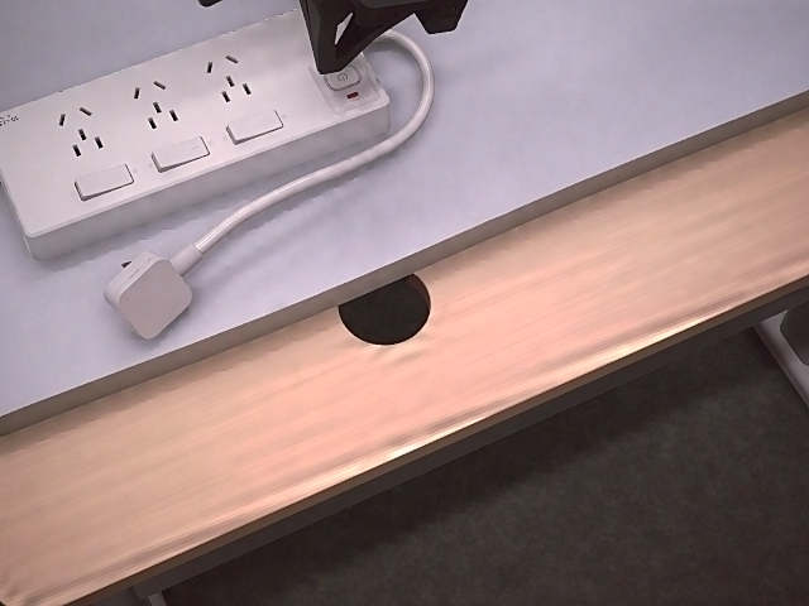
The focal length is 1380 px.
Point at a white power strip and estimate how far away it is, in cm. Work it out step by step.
Location: (261, 87)
Endpoints: (5, 193), (365, 56)
Span in the image = √((365 − 5)² + (193 − 56)²) = 385 px
Physical span ≈ 21.6 cm
Distance = focal length × physical span ÷ span in the image = 1380 × 21.6 ÷ 385 = 77.4 cm
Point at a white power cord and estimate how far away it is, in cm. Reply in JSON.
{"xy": [134, 291], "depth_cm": 71.1}
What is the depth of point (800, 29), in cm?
84.5
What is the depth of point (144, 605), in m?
1.11
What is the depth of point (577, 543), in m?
1.35
